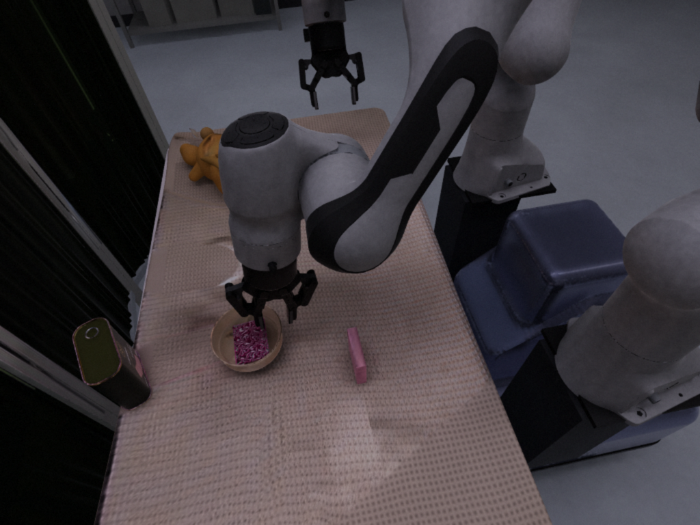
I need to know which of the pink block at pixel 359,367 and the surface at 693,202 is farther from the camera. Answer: The pink block at pixel 359,367
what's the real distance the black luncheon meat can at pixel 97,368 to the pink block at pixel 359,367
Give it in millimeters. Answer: Around 383 mm
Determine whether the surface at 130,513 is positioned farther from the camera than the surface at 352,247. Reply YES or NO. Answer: YES
